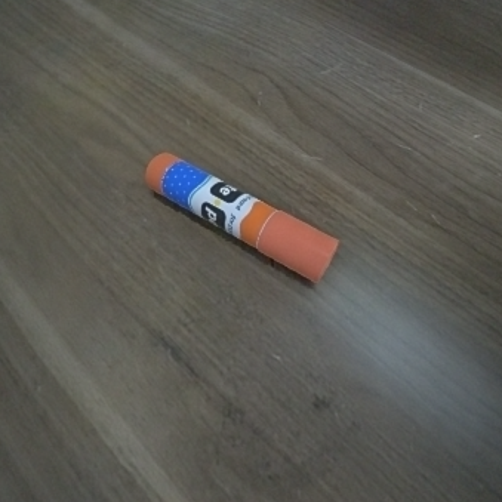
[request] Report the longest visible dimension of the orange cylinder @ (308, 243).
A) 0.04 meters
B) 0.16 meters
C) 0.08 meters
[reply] A
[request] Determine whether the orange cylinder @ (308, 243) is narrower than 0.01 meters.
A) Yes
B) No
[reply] B
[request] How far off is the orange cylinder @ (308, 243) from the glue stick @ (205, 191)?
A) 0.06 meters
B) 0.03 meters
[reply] A
